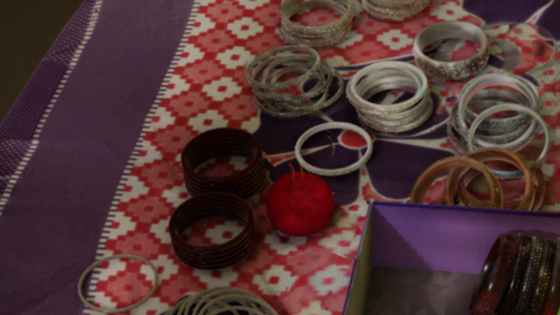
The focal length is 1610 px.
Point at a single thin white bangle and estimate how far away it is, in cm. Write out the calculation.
Position in the image: (356, 167)
Opposite edges: (295, 149), (372, 149)
Size in pixels = 372 - 295 = 77 px
Physical size: about 6.3 cm
Depth = focal length * physical size / size in pixels = 1610 * 6.3 / 77 = 131.7 cm
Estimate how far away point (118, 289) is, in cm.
123.4
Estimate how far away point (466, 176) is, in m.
1.279
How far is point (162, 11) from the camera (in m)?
1.503
